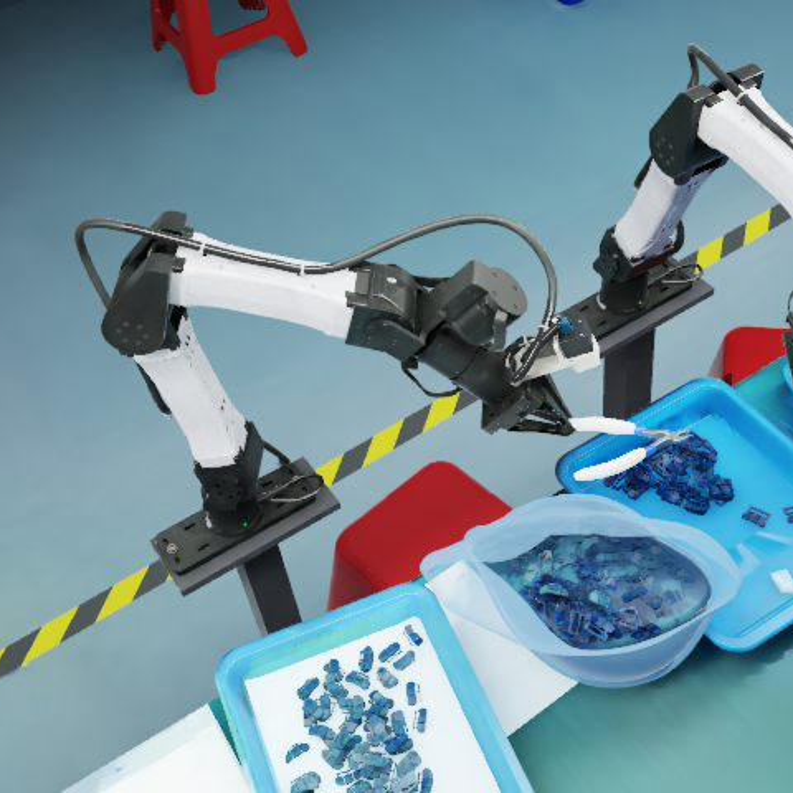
- Do you know how wide the translucent container at (x=489, y=560) is?
- 0.25 m
- How far is the blue tray at (x=456, y=663) from me, looking through this camera?
- 1.28 m
- What is the Euclidean distance between the white handled cutting pliers at (x=603, y=468) and the white liner at (x=465, y=757)?
- 0.34 m
- Find the distance between the white liner at (x=465, y=757) and the camera.
- 1.24 m
- What distance is the white handled cutting pliers from the camera at?
- 1.24 m
